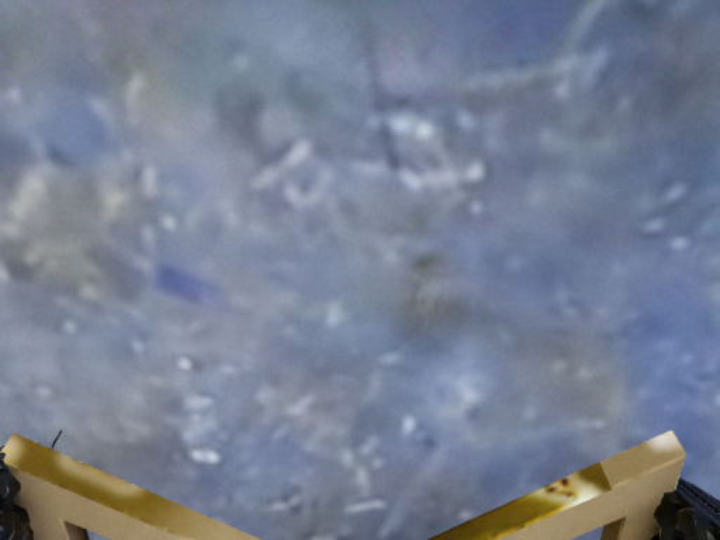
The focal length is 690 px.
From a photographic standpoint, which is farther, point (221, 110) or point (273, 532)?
point (273, 532)

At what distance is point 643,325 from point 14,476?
0.091 metres

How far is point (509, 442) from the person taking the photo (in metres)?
0.120

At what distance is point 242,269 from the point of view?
108 millimetres

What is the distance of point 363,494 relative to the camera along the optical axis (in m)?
0.127

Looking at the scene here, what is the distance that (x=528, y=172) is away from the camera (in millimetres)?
99

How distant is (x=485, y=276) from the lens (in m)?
0.106

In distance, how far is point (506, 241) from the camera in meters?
0.104

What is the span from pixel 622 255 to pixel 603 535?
40mm

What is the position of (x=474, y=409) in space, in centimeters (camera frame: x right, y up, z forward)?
(1.9, -2.4, 11.8)

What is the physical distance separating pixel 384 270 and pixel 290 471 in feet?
0.144

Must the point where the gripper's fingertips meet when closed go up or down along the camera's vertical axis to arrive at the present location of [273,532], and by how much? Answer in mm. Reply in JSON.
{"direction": "down", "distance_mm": 19}

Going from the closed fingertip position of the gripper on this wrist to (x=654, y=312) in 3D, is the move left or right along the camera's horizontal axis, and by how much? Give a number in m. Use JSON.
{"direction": "right", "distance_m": 0.048}

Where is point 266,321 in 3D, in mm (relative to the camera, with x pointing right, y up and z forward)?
(-15, -8, 112)

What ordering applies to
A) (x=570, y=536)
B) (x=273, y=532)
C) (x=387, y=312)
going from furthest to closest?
1. (x=273, y=532)
2. (x=387, y=312)
3. (x=570, y=536)

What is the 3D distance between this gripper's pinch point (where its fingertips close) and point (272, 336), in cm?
2.8

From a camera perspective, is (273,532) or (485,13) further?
(273,532)

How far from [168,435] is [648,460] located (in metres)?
0.079

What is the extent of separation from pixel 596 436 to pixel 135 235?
83mm

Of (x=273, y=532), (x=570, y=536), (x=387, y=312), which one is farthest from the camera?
(x=273, y=532)

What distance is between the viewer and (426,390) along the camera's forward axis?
0.116m

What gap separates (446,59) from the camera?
0.093m

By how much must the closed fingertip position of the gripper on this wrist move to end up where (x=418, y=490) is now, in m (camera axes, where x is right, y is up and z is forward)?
(0.013, -0.009, 0.028)

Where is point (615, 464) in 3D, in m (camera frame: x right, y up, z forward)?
(0.032, -0.024, 0.086)

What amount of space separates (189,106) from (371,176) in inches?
1.08

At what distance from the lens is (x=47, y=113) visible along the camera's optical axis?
0.098 metres
